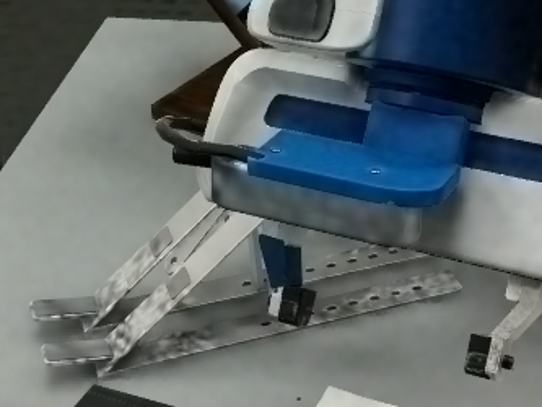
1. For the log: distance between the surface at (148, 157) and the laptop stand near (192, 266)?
22.7 centimeters
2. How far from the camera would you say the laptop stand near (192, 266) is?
87.8 centimeters
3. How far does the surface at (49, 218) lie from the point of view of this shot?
102.9 centimeters
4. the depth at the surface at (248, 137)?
67.9 centimeters
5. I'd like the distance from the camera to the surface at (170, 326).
92.2 centimeters
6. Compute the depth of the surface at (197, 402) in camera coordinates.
86.2 centimeters
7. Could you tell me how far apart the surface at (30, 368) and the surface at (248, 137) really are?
28.4 centimeters
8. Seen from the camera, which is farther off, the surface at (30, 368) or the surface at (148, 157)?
The surface at (148, 157)
